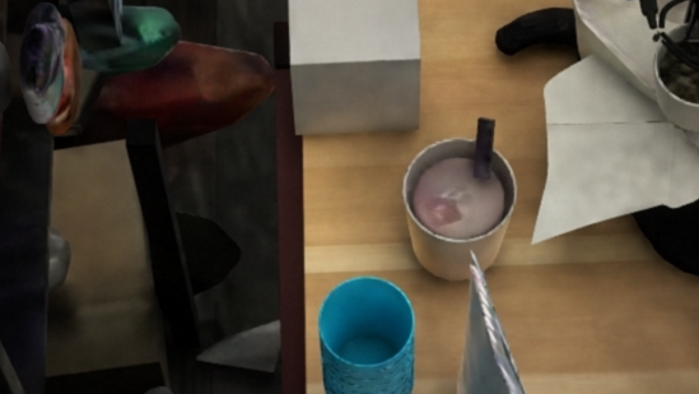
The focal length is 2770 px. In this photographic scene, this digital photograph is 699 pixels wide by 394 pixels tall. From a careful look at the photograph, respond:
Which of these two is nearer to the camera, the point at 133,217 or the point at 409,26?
the point at 409,26

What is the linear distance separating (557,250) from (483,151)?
0.494ft

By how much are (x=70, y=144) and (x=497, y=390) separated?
1443mm

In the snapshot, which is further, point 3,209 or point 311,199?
point 3,209

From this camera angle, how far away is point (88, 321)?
3361mm

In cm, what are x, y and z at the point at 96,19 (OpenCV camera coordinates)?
(-30.0, -21.0, 327.4)

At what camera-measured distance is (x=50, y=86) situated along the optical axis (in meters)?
2.65

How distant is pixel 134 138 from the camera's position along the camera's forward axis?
294.1 cm

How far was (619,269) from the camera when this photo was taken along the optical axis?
8.263 ft

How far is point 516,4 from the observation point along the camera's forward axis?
262.6 centimetres

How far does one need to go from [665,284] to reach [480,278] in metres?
0.32

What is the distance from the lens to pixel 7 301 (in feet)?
10.37

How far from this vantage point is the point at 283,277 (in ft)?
8.42

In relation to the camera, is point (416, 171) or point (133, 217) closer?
point (416, 171)

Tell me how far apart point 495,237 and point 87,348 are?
40.67 inches

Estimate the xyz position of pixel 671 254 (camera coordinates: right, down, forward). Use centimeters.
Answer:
(29.1, 5.2, 250.3)

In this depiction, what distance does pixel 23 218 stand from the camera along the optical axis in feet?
10.50
